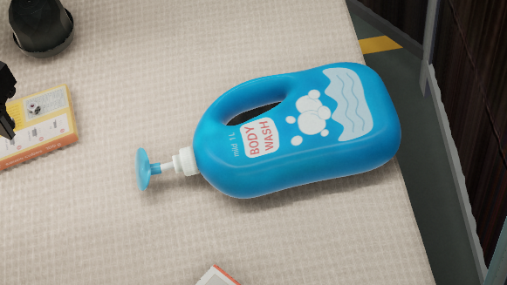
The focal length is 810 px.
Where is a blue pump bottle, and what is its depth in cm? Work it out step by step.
Location: (343, 134)
Opposite edges: (193, 151), (394, 106)
Span in the image = sqrt((394 - 193)**2 + (151 - 106)**2) = 206 px
Physical span ~ 22.4 cm
Depth = focal length * physical span / span in the image = 810 * 22.4 / 206 = 88.1 cm
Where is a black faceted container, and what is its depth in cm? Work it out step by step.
Location: (32, 32)
Opposite edges: (13, 31), (62, 6)
Span in the image = sqrt((62 - 13)**2 + (31 - 6)**2) = 55 px
Physical span ~ 6.9 cm
Depth = focal length * physical span / span in the image = 810 * 6.9 / 55 = 101.6 cm
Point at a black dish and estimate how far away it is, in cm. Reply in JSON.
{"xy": [50, 54], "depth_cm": 104.8}
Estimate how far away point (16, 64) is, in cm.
106.1
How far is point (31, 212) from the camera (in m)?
0.939
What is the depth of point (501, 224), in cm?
132.5
